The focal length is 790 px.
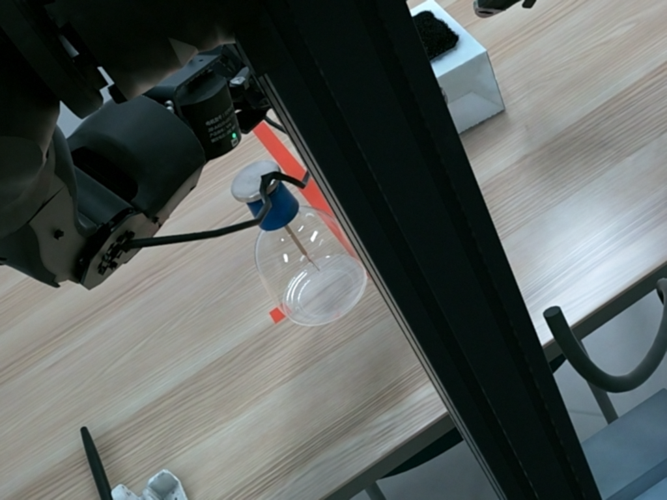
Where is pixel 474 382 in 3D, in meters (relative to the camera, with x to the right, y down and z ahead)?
(0.080, 0.075, 0.446)

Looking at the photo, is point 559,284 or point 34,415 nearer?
point 559,284

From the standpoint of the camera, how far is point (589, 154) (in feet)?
2.52

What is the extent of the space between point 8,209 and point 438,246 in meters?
0.19

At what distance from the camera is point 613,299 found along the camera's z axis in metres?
0.65

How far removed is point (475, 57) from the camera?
0.81 metres

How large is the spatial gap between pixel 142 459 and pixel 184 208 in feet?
1.15

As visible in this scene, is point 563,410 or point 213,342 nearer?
point 563,410

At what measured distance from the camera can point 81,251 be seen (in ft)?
1.47

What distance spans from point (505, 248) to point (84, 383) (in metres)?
0.46

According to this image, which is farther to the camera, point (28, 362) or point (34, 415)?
point (28, 362)

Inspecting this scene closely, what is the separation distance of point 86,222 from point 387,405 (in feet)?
1.05

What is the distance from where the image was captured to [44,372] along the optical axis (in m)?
0.87

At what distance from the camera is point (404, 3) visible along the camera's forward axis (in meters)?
0.30

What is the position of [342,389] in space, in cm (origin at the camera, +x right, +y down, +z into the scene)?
(0.8, 12.2, 69.2)

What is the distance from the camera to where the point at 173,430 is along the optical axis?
2.421 feet

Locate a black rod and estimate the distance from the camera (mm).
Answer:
(97, 466), 716 mm

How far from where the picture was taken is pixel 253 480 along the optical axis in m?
0.66
